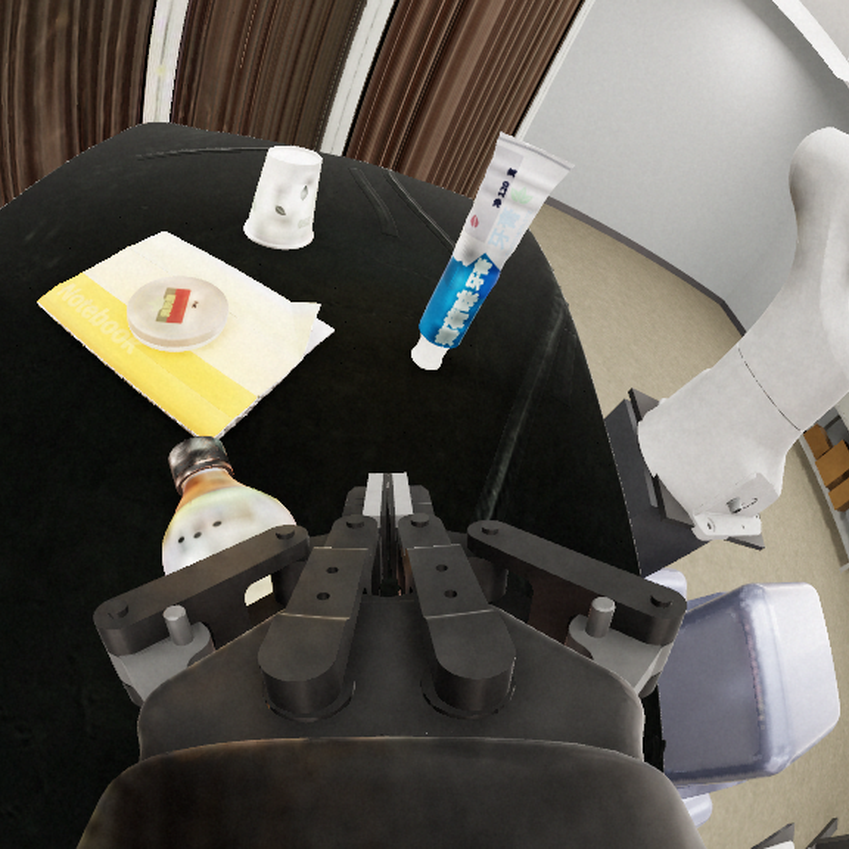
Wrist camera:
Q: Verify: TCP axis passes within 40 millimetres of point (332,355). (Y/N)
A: N
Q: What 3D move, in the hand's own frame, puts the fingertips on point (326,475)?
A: left by 1.5 inches / down by 1.3 inches / forward by 4.5 inches
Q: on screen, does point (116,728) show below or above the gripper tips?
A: below
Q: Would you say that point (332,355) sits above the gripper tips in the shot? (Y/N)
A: Y
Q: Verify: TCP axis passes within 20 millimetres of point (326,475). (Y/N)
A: N
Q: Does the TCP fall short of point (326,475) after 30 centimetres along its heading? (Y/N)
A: N
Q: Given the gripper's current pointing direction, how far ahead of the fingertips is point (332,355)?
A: approximately 7.7 inches
